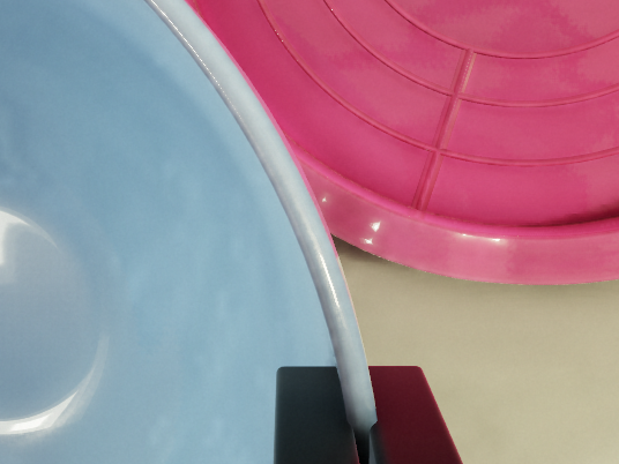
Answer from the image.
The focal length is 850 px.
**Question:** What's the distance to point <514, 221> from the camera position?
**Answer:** 18.8 centimetres

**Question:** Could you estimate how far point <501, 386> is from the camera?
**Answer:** 19.8 centimetres

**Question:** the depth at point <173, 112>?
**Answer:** 13.0 centimetres

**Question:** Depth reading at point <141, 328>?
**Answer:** 15.1 centimetres

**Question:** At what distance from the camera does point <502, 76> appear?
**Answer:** 18.4 centimetres

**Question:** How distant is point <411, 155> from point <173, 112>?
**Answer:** 7.4 centimetres

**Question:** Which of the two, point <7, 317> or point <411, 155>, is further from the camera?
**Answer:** point <411, 155>

